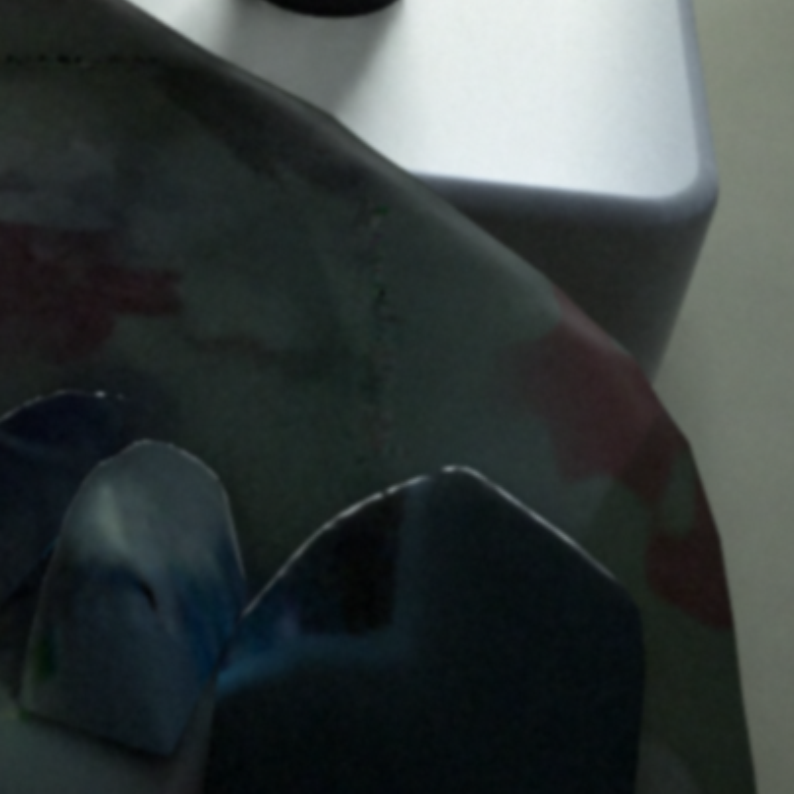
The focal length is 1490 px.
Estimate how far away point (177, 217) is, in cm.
64.8
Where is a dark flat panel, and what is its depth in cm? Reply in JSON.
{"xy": [390, 679], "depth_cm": 48.5}
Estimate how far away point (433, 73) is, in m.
1.047
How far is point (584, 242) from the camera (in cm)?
99.1
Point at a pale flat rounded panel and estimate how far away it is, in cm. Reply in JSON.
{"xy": [134, 659], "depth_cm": 47.9}
